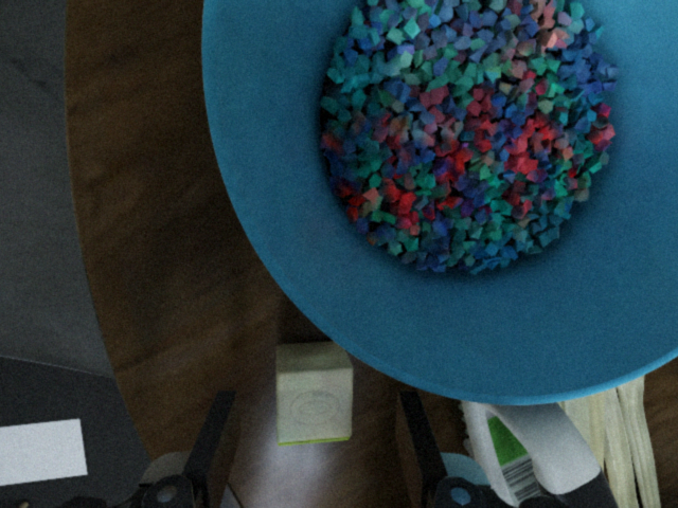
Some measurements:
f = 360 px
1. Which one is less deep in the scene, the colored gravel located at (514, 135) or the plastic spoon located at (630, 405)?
colored gravel
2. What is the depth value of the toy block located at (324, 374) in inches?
5.2
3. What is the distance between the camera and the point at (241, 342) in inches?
6.1
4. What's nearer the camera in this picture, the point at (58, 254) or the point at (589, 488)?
point at (589, 488)
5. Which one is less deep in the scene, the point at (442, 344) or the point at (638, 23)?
point at (442, 344)
